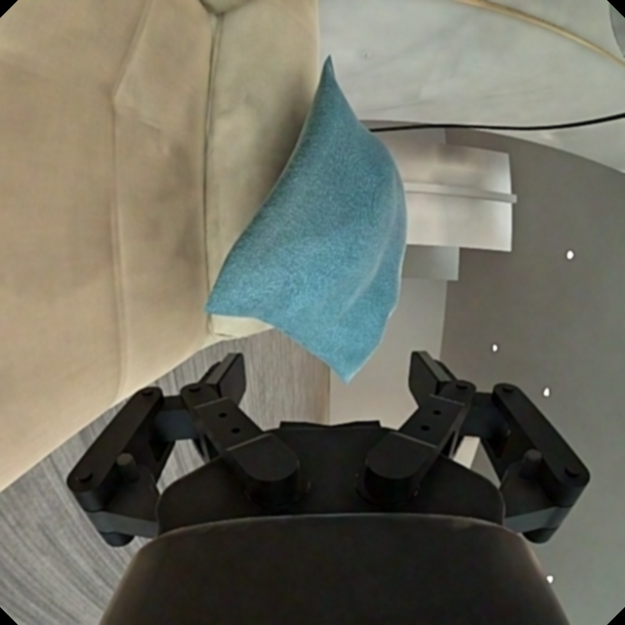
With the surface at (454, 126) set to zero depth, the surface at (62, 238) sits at -896 mm.
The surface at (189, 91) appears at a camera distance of 280 mm.
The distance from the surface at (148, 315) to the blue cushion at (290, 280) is 151 mm.
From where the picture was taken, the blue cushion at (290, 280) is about 301 mm away.
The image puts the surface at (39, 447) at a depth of 142 mm.
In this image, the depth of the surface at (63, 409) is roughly 167 mm.
